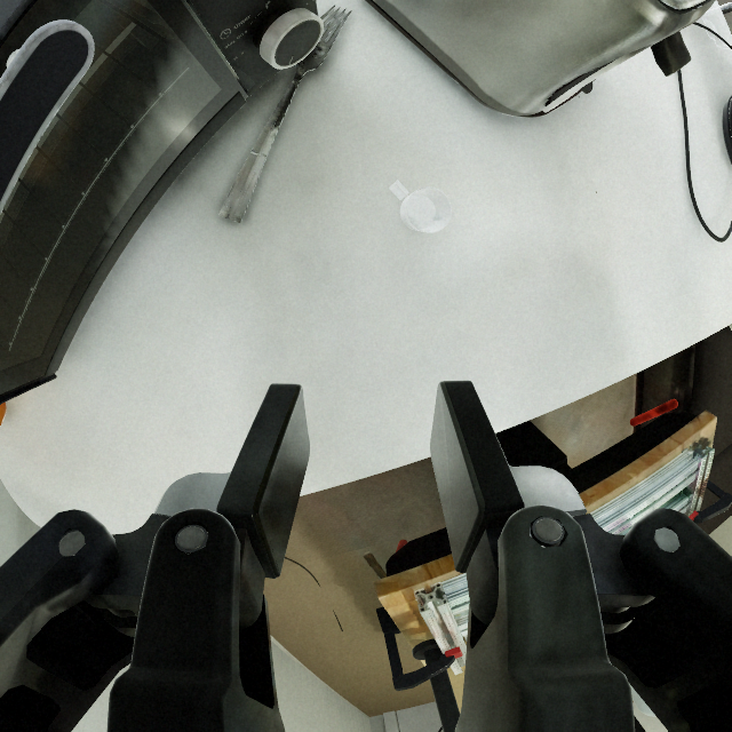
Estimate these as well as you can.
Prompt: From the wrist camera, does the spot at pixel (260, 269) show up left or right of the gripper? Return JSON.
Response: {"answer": "left"}

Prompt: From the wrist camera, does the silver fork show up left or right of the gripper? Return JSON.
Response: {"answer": "left"}

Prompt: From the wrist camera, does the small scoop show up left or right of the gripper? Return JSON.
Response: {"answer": "right"}

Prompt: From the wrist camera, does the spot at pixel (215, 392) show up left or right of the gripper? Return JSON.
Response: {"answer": "left"}

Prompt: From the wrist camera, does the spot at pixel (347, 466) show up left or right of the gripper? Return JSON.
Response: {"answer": "left"}

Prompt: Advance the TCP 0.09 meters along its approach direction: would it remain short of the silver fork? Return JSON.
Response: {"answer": true}

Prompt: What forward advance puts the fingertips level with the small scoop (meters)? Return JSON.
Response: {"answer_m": 0.226}

